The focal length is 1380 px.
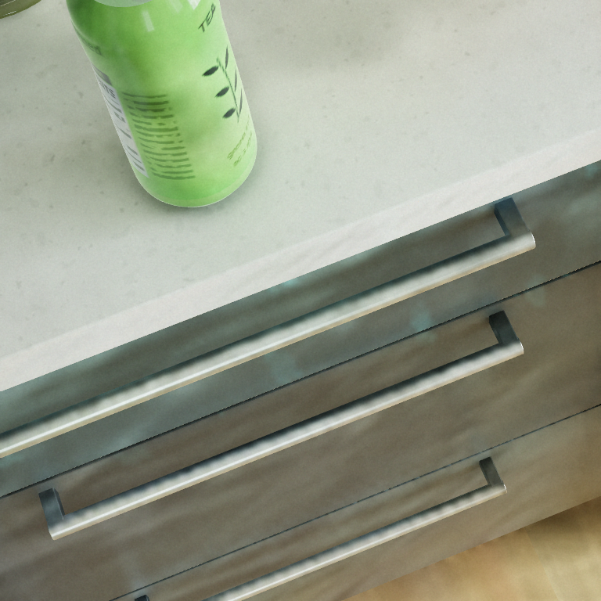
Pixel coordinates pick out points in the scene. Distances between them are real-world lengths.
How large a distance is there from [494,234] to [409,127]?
4.66 inches

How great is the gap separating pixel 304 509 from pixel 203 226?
0.477 metres

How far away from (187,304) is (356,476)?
1.437 feet

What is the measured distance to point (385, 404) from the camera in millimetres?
913

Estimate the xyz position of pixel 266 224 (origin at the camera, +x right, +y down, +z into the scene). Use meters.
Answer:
(-0.018, -0.040, 0.717)

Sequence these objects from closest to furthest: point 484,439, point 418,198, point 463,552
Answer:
point 418,198, point 484,439, point 463,552

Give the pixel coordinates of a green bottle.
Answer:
[207, 149]

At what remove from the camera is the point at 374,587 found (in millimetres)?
1466

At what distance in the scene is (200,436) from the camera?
0.927 metres

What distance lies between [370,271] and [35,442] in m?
0.214

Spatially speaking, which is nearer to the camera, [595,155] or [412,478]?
[595,155]

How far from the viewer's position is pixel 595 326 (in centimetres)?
102.3

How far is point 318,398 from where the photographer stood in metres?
0.946

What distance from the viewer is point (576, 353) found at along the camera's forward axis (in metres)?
1.058

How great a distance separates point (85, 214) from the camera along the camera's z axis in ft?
2.399

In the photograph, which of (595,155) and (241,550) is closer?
(595,155)

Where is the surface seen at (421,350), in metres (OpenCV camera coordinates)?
(0.082, 0.034, 0.938)

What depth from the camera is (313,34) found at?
76.4 centimetres
